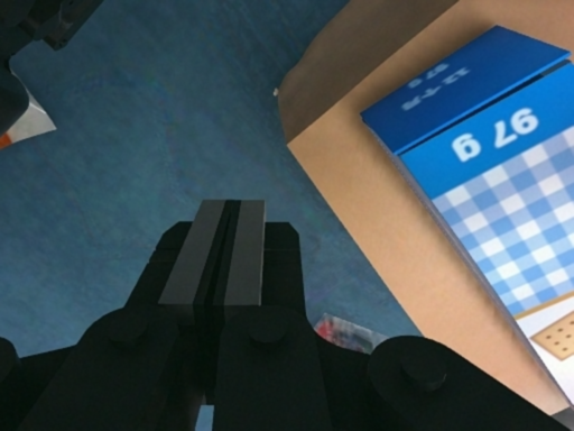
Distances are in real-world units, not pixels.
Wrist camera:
So how far is pixel x=253, y=275 from pixel x=521, y=219? Answer: 10.5 centimeters
So how far is pixel x=557, y=101 from pixel x=485, y=361? Answer: 15.9 centimeters
So how far is pixel x=466, y=235 from pixel x=464, y=127? Answer: 3.6 centimeters
Along the viewing direction, how far away is pixel x=464, y=127? Answer: 11.8 centimeters
In terms of distance to the camera, which is greater: pixel x=253, y=275 or pixel x=466, y=235? Answer: Pixel x=466, y=235
Of the two, pixel x=431, y=181 and pixel x=485, y=361, which is closest to the camera? Answer: Pixel x=431, y=181
Is the gap between the camera and pixel x=521, y=219 smaller than 6 centimeters? Answer: No
Report the depth value at pixel x=557, y=101. Answer: 11.5 centimeters
